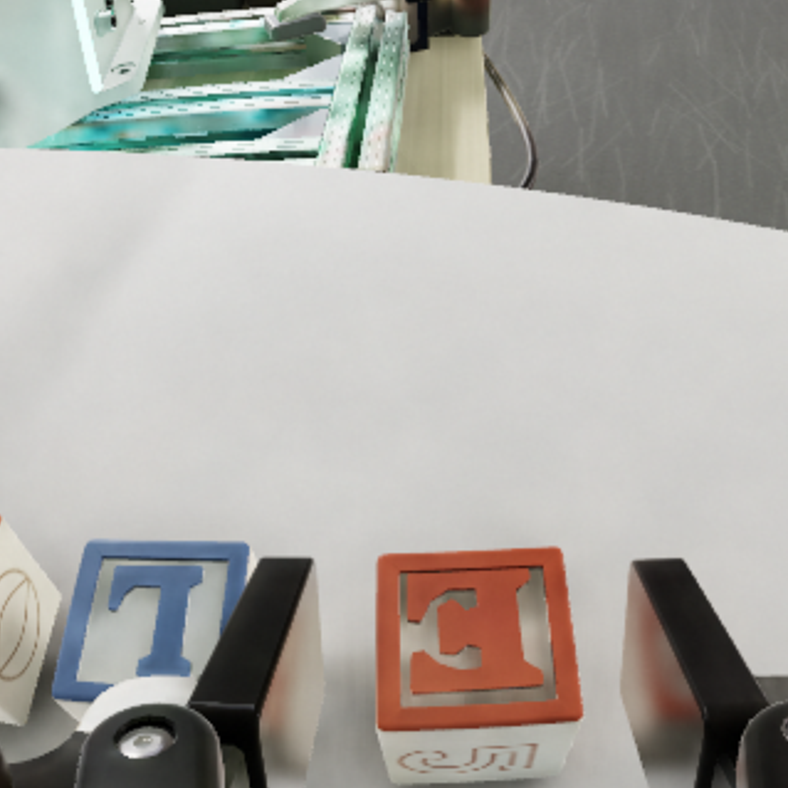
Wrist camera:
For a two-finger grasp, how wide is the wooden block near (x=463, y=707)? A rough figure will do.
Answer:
Close to 3 cm.
